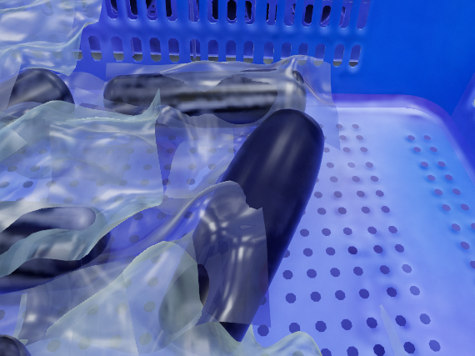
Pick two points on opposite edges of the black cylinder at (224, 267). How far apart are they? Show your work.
True size ≈ 6.1 cm
Edges: (181, 209), (269, 327)
Apparent size = √((269 - 181)² + (327 - 209)²) = 147 px
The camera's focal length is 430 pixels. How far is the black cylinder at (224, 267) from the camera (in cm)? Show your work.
Distance = focal length · true size / apparent size = 430 · 6.1 / 147 = 17.8 cm
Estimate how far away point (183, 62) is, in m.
0.315
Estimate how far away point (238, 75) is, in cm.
29.2
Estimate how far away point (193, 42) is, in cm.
38.1
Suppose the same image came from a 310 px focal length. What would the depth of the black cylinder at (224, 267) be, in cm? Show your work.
Distance = focal length · true size / apparent size = 310 · 6.1 / 147 = 12.9 cm
